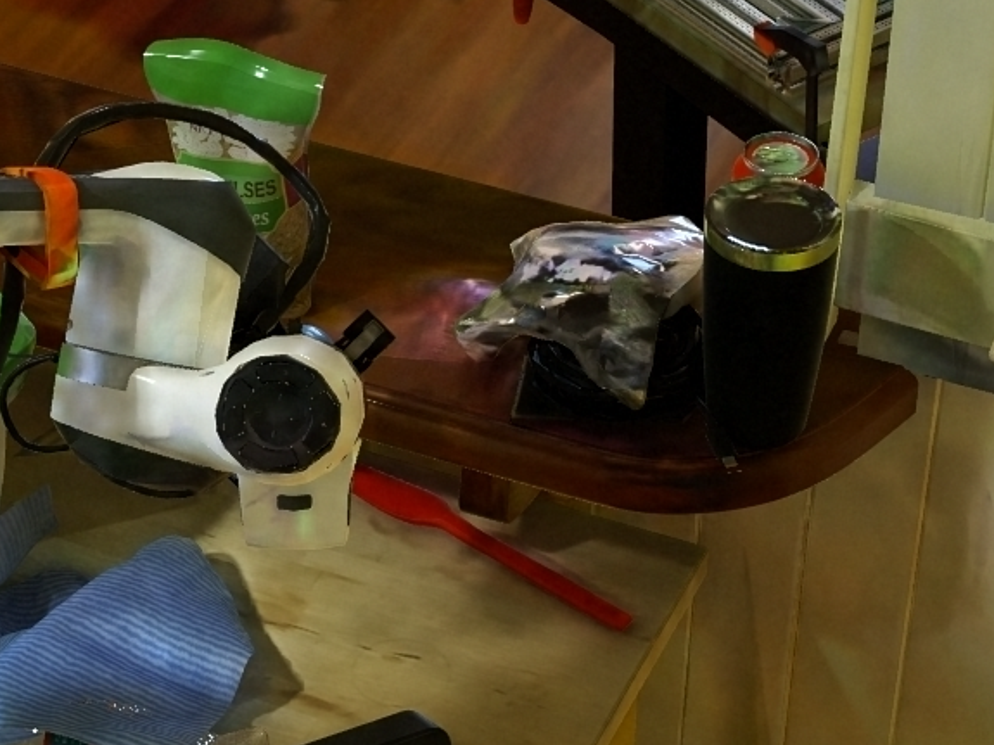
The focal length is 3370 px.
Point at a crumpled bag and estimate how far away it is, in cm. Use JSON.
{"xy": [595, 298], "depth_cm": 228.6}
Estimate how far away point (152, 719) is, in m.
2.23
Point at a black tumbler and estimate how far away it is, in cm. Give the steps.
Location: (751, 386)
Edges: (702, 329), (824, 340)
Span in the image = sqrt((824 - 702)^2 + (340 - 329)^2) = 122 px
Actual span: about 8.1 cm
Distance from the camera = focal length * actual span / span in the image = 3370 * 8.1 / 122 = 223.7 cm
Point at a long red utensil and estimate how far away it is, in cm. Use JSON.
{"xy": [414, 503], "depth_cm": 245.8}
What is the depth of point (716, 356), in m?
2.24
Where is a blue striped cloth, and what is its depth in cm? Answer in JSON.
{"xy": [152, 649], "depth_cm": 228.3}
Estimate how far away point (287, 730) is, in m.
2.28
